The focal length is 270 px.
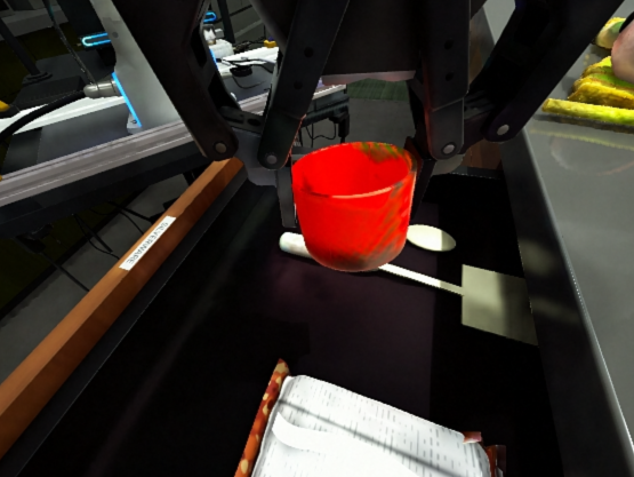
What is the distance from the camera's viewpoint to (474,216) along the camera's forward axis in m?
0.355

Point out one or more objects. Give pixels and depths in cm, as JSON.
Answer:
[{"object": "turner", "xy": [502, 293], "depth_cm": 28.1}, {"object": "cream-white spoon", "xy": [438, 239], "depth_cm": 32.2}]

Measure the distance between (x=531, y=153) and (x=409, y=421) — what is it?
233mm

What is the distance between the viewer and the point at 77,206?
363 millimetres

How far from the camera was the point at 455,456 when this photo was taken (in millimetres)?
167

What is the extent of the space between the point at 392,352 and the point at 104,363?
0.238m

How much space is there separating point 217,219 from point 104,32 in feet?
2.766

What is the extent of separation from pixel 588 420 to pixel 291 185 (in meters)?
0.168

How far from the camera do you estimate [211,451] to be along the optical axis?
0.207 metres

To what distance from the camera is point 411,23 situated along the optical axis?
7.6cm

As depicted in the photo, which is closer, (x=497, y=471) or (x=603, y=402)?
(x=603, y=402)

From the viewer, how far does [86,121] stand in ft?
1.529

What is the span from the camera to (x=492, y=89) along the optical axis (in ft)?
0.370

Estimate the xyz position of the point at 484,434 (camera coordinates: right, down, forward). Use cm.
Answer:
(12.4, 14.5, 21.1)

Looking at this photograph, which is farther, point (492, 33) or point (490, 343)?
point (492, 33)

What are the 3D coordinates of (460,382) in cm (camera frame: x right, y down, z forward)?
(11.8, 11.9, 23.4)

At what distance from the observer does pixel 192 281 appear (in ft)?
0.933

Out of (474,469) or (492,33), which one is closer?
(474,469)
